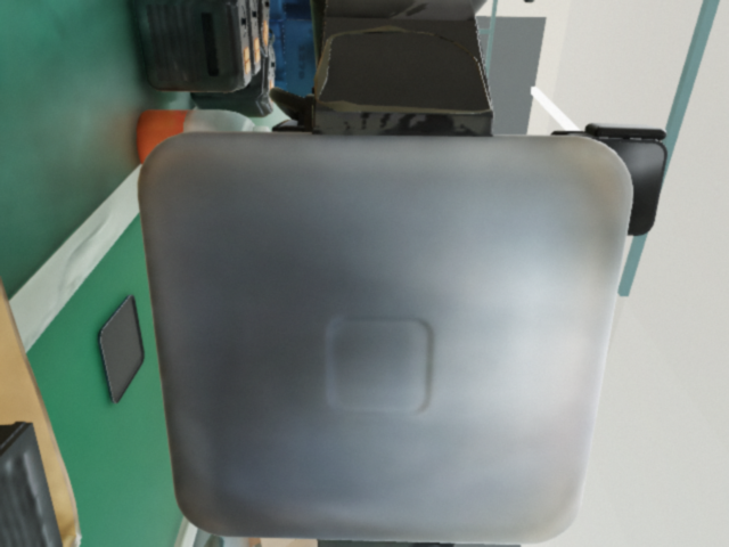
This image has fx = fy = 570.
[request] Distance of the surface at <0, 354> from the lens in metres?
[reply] 0.246
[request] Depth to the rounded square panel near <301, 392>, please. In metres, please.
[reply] 0.095
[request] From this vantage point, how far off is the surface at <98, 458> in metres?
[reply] 0.468
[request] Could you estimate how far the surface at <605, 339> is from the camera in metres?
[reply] 0.091
